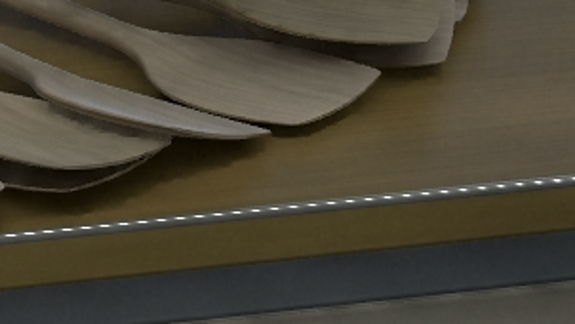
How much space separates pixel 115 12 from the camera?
1930mm

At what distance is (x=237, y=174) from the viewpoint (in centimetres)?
175.2

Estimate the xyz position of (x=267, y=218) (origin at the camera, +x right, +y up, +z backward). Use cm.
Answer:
(-0.9, -2.4, -172.0)

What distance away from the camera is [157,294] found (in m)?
1.727

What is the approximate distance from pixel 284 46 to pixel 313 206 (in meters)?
0.160

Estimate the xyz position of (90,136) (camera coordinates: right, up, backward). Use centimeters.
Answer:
(-8.5, 1.1, -173.3)

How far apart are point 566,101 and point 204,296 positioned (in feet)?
0.713

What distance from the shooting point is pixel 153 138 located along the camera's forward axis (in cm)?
173.2

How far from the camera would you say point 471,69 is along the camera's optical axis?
1.882 m

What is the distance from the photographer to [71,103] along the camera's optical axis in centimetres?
174.6

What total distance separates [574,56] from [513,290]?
158 mm

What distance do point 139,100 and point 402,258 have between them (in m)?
0.143

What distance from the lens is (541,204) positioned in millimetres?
1766

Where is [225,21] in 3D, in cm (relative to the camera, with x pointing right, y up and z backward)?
(-3.0, 6.7, -192.5)

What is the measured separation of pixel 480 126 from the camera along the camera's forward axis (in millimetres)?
1817

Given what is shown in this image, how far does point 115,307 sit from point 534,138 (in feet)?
0.708

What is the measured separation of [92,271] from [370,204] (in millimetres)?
126

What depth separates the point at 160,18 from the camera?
1.926 meters
